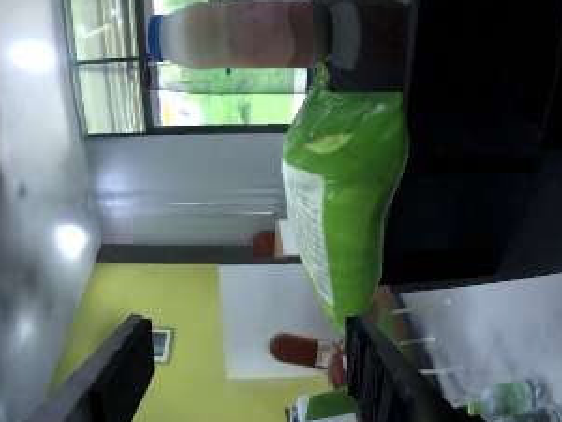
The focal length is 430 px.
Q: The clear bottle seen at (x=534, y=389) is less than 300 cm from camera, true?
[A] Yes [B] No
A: A
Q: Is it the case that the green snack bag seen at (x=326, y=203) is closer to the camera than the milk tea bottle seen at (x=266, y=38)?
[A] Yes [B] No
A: A
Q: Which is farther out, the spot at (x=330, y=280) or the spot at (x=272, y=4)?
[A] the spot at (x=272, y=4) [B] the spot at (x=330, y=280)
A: A
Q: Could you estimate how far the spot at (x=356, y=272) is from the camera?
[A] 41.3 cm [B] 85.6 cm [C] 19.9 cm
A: C
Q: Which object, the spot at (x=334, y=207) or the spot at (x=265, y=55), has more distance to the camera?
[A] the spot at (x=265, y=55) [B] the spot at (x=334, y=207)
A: A
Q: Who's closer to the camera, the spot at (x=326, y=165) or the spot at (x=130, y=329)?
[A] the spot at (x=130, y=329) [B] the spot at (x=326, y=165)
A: A
